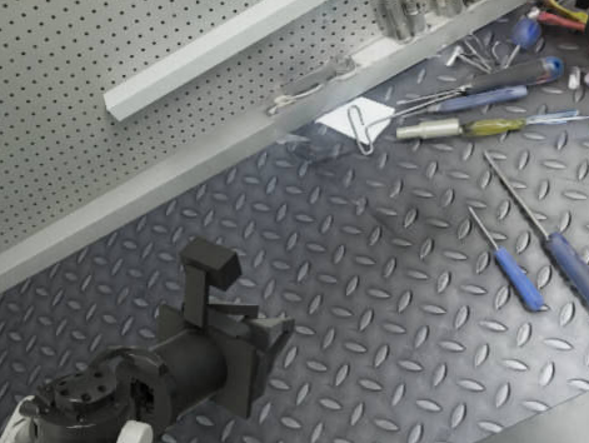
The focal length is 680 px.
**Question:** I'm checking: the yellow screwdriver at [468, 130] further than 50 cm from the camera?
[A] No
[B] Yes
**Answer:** [B]

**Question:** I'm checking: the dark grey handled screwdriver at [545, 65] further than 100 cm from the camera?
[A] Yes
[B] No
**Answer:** [B]

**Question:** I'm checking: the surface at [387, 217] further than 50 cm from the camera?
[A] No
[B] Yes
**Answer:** [B]

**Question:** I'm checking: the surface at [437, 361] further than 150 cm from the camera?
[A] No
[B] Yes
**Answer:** [A]

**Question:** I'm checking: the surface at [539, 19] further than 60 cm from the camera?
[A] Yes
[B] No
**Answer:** [A]

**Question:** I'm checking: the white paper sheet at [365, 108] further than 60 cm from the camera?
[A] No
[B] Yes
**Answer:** [B]

